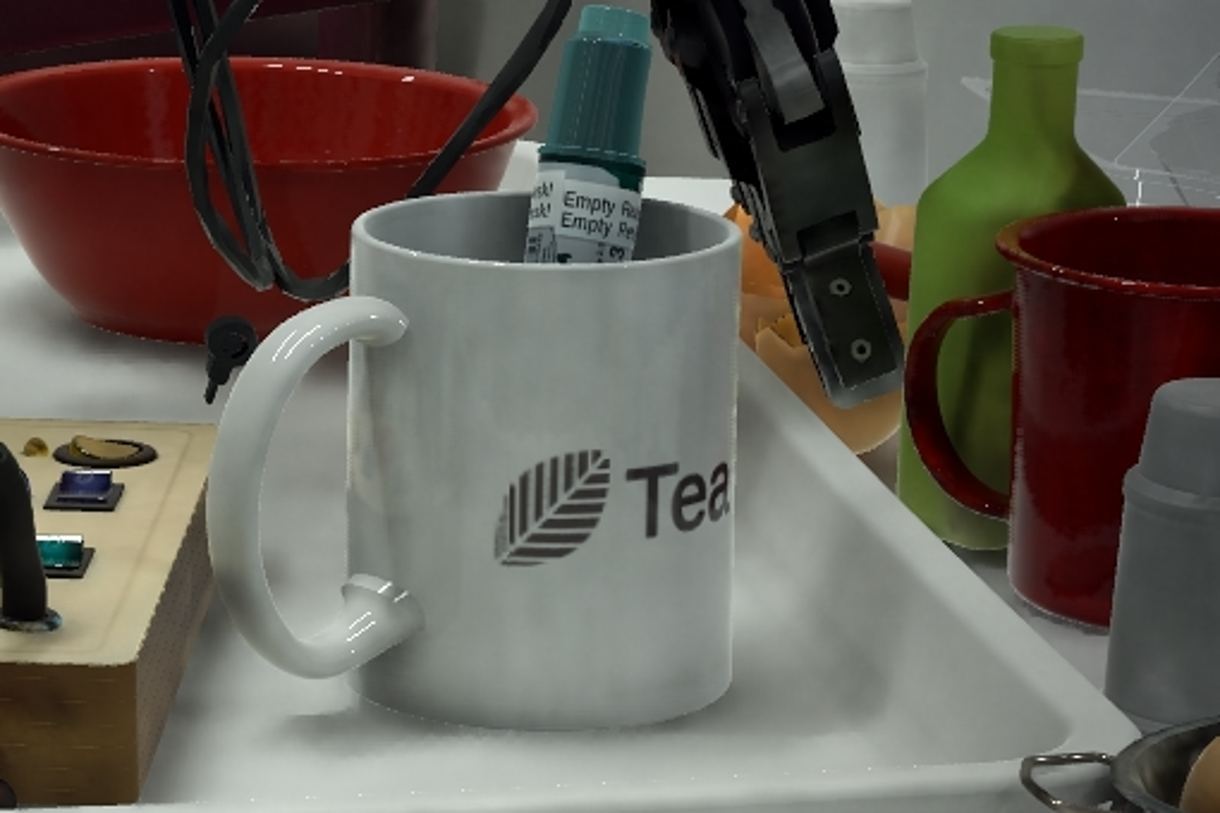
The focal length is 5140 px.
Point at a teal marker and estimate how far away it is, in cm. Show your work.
Pixel: (587, 225)
Opposite edges: (548, 131), (640, 144)
Apparent size = √((640 - 548)² + (144 - 131)²) = 93 px
True size ≈ 2.0 cm
Distance = focal length · true size / apparent size = 5140 · 2.0 / 93 = 110.5 cm
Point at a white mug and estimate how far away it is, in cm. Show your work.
Pixel: (560, 522)
Opposite edges: (213, 453), (734, 466)
Apparent size = √((734 - 213)² + (466 - 453)²) = 521 px
True size ≈ 10.9 cm
Distance = focal length · true size / apparent size = 5140 · 10.9 / 521 = 107.5 cm
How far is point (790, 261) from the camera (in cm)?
122.7
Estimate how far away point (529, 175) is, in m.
1.509
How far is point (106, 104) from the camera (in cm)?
147.3
